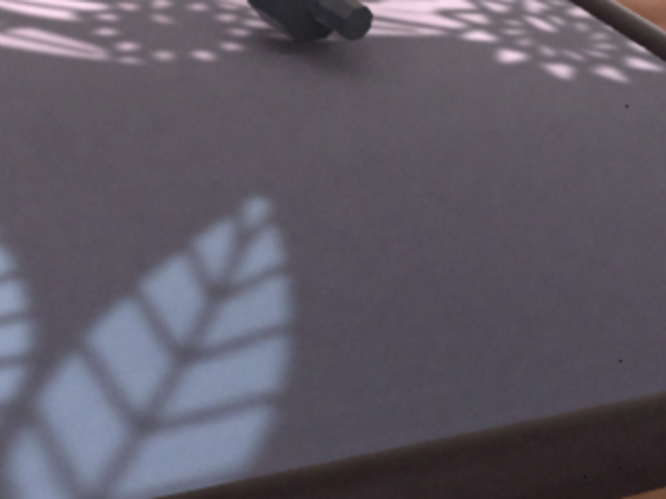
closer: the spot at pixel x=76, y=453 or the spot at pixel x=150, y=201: The spot at pixel x=76, y=453
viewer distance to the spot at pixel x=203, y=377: 3.1 in
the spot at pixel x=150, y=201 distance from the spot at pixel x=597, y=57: 2.5 in
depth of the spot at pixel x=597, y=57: 5.4 in
